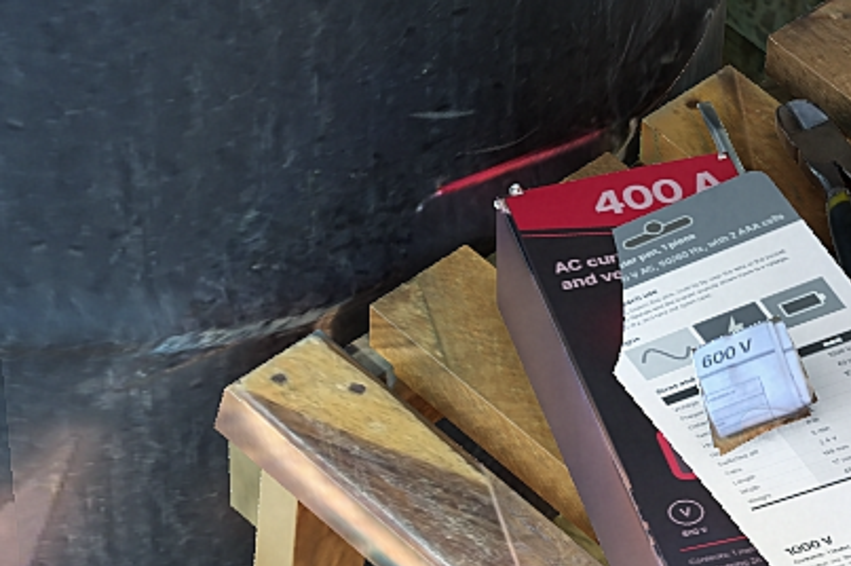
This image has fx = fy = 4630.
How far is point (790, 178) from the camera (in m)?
2.01
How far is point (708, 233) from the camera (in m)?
1.89
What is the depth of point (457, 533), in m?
1.86
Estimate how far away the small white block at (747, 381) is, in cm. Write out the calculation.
Actual size ~ 4.1 cm
Edge pixels: (727, 334), (769, 430)
Apparent size = sqrt((769 - 727)**2 + (430 - 334)**2) = 105 px
Distance from the camera = focal length * actual size / apparent size = 4630 * 4.1 / 105 = 180.8 cm
